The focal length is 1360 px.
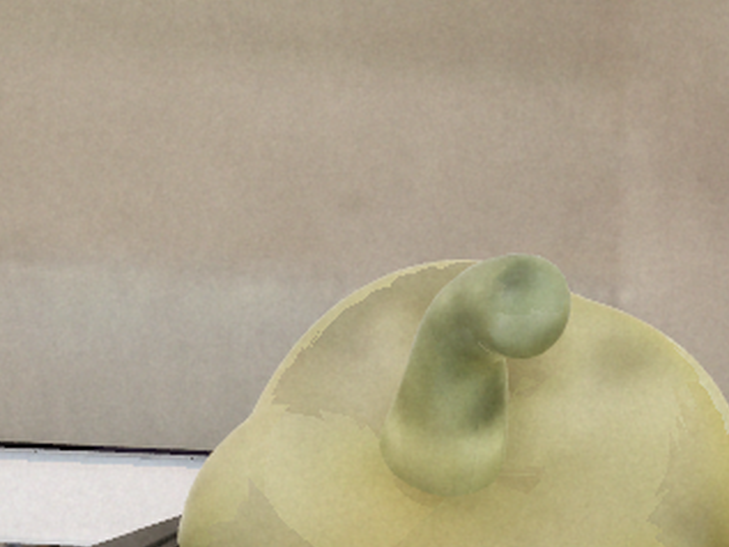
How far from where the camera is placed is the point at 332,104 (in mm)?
282

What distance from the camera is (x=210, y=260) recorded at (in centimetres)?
28.1

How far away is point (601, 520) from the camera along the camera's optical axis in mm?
92

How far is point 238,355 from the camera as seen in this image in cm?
27.8

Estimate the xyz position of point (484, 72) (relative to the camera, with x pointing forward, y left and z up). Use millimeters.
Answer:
(280, -25, 41)

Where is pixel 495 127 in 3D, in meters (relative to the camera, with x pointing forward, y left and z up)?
(0.278, -0.027, 0.030)

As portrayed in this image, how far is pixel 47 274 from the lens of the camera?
287 mm

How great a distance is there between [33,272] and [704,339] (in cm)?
13.8

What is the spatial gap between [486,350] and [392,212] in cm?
19.1

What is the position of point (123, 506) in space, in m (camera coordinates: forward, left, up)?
(0.190, 0.033, -0.032)

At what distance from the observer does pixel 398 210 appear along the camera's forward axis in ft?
0.912

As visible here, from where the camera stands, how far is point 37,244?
0.288m

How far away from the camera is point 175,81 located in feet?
0.944

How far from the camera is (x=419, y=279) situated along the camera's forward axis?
109 millimetres
